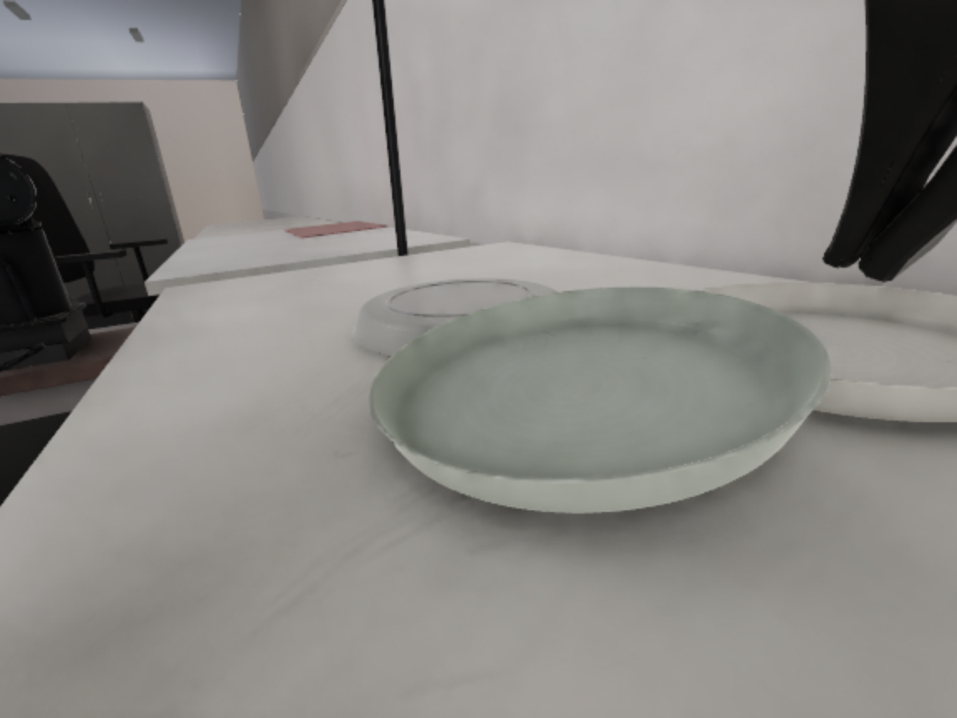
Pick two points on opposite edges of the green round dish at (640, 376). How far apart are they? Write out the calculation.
Actual span: about 17.2 cm
Edges: (370, 412), (827, 388)
Span in pixels = sqrt((827 - 370)^2 + (412 - 388)^2) = 458 px
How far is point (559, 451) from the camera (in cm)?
17.1
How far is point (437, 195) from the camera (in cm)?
115.1
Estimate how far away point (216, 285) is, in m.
0.673
